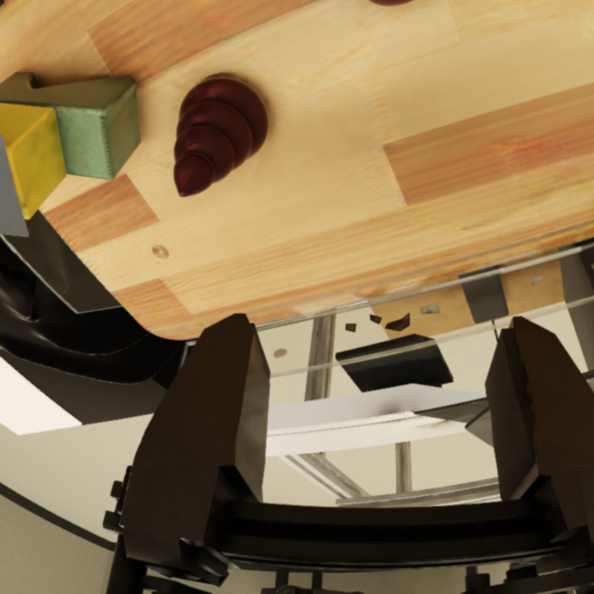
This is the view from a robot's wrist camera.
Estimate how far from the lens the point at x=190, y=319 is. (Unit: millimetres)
The depth is 266 mm.
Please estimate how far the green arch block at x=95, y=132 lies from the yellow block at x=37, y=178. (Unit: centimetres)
They're about 2.6 cm apart.
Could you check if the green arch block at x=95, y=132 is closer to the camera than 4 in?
No
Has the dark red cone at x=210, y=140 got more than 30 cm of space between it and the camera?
No
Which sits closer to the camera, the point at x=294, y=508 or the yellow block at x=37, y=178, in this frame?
Closer: the point at x=294, y=508
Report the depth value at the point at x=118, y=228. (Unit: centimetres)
Around 22.1 cm.
